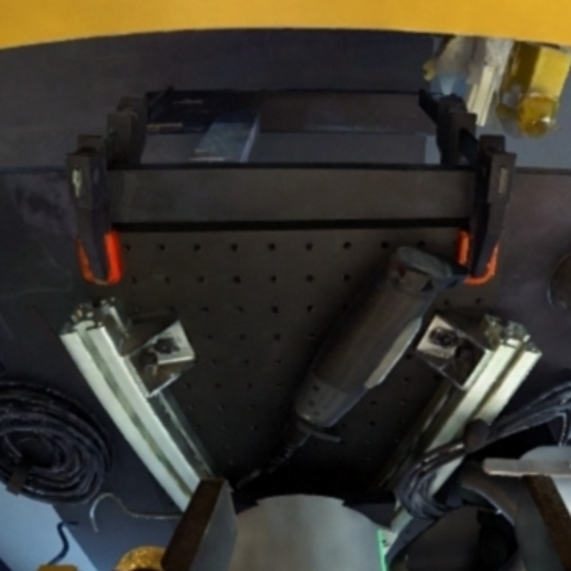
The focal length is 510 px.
| the dark grey cylinder at (329,377) depth from viewpoint | 35.8 cm. |
| the metal cup at (570,285) depth from viewpoint | 33.7 cm. |
| the surface at (396,526) depth from viewpoint | 46.0 cm. |
| the surface at (241,524) depth from viewpoint | 42.0 cm. |
| the surface at (544,437) depth from viewpoint | 42.1 cm. |
